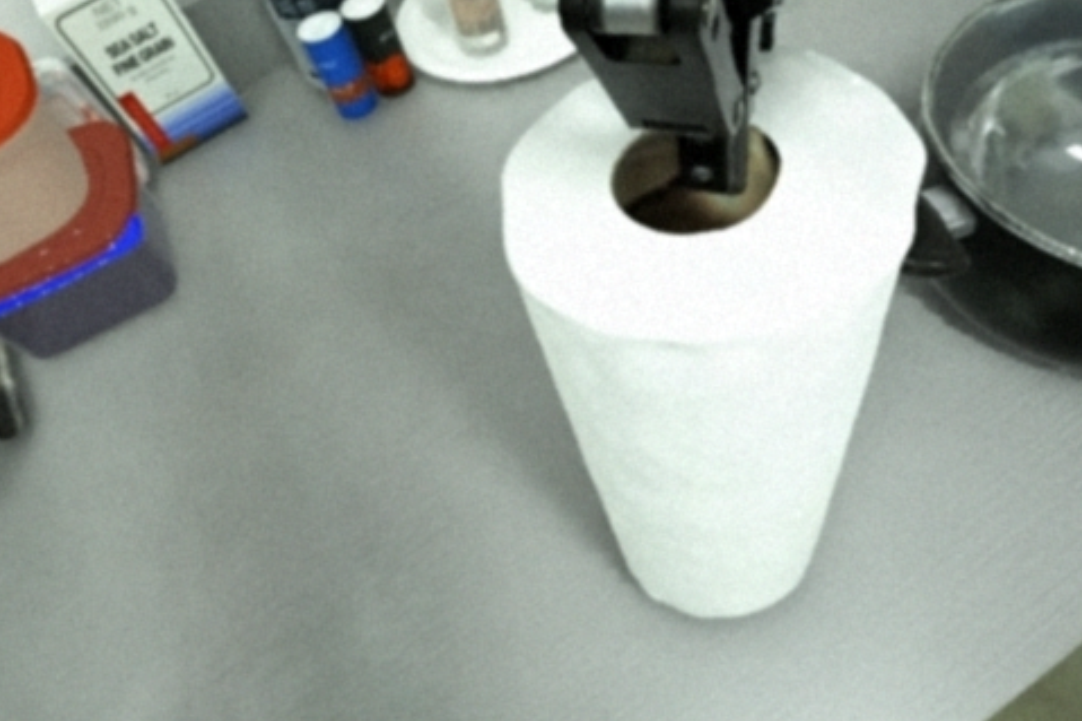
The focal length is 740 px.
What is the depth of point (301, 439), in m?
0.529
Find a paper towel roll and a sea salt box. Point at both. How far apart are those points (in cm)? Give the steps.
Paper towel roll: pixel (674, 392), depth ≈ 18.5 cm
Sea salt box: pixel (186, 105), depth ≈ 70.4 cm
Offset in the image plane ≈ 41.4 cm
Depth offset = 70.4 − 18.5 = 51.9 cm
Distance = √(offset in the image plane² + depth offset²) = √(41.4² + 51.9²) = 66.4 cm
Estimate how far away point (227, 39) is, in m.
0.735
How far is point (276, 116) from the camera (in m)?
0.739
